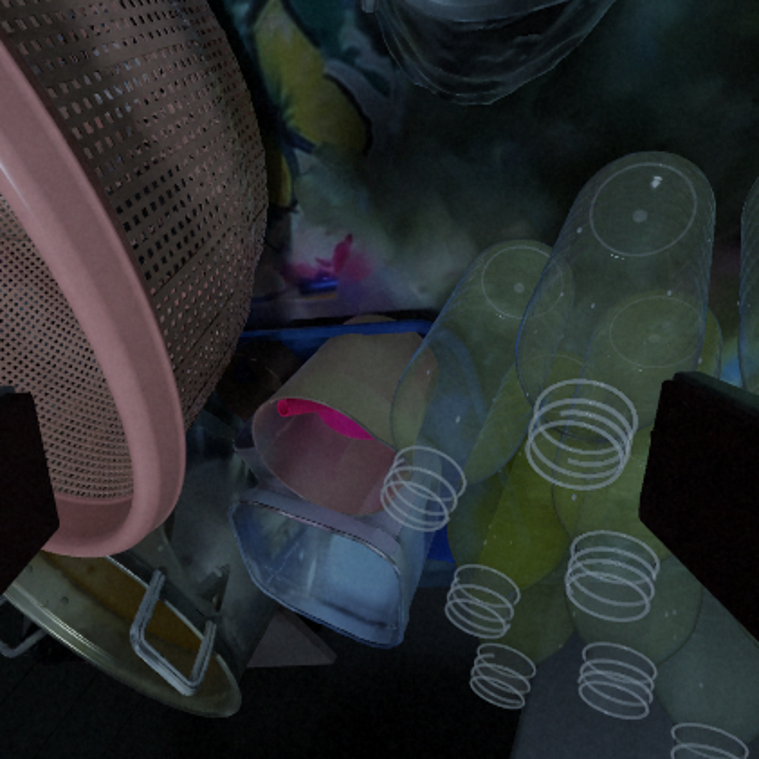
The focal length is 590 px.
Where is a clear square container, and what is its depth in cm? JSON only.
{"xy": [283, 536], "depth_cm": 51.3}
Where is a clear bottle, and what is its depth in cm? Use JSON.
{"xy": [633, 310], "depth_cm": 18.8}
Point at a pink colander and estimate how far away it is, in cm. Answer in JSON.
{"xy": [137, 350], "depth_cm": 20.2}
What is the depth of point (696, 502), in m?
0.072
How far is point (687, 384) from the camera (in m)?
0.076
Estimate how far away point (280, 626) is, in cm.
86.3
